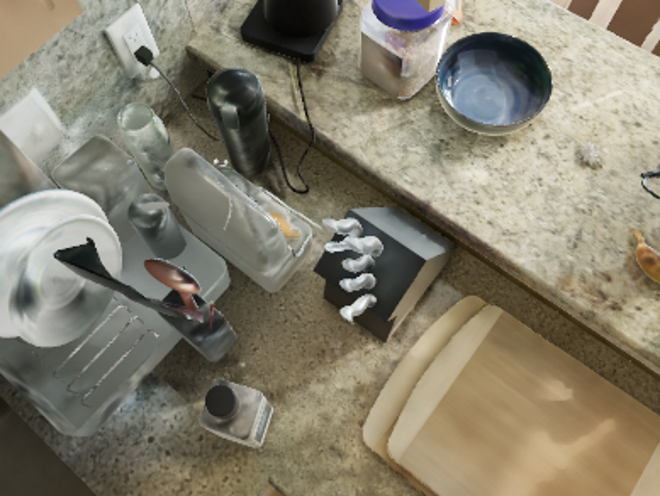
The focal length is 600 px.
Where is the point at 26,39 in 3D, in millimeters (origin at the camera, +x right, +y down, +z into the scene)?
(-251, -172, 490)

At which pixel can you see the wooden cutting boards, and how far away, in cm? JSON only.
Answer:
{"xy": [489, 383], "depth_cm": 92.3}

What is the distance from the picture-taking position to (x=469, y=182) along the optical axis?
0.97m

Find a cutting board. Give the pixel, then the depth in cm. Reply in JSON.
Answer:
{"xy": [431, 347], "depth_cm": 96.4}

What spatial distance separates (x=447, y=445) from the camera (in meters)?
0.89

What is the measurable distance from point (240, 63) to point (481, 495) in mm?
819

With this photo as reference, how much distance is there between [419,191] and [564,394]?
0.38 metres

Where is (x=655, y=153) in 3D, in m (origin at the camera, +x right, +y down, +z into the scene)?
(0.533, -0.154, 0.984)

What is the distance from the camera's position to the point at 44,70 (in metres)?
0.89

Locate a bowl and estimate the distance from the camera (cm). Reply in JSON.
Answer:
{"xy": [503, 65], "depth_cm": 104.0}

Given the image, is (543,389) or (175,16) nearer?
(543,389)

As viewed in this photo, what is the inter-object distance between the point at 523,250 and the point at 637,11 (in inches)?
55.32

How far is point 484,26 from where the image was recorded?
1103 mm

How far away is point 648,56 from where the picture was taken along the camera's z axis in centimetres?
106.3

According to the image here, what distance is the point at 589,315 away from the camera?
88.1cm

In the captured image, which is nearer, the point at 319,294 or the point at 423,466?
the point at 423,466

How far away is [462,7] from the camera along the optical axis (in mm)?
1123

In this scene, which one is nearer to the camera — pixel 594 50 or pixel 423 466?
pixel 423 466

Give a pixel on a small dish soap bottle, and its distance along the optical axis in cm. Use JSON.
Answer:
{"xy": [248, 420], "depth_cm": 81.2}

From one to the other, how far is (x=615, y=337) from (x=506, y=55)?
0.50m

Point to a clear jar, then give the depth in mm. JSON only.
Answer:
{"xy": [396, 67], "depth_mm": 971}

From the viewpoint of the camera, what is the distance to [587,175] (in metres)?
0.97
